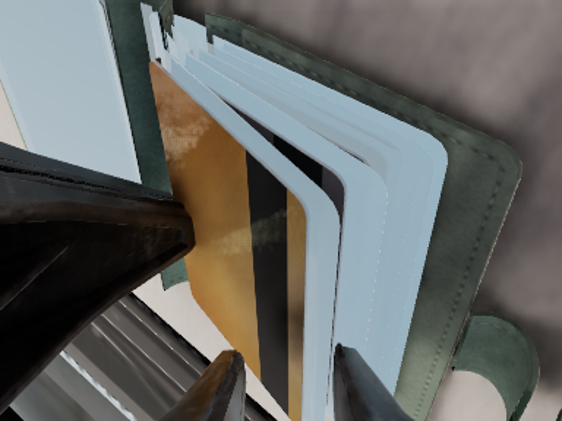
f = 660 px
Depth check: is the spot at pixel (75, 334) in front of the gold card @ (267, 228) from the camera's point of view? no
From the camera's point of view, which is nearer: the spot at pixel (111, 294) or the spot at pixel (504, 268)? the spot at pixel (504, 268)
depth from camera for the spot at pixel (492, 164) 0.109m
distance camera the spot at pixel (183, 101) 0.133m
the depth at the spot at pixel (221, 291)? 0.172m
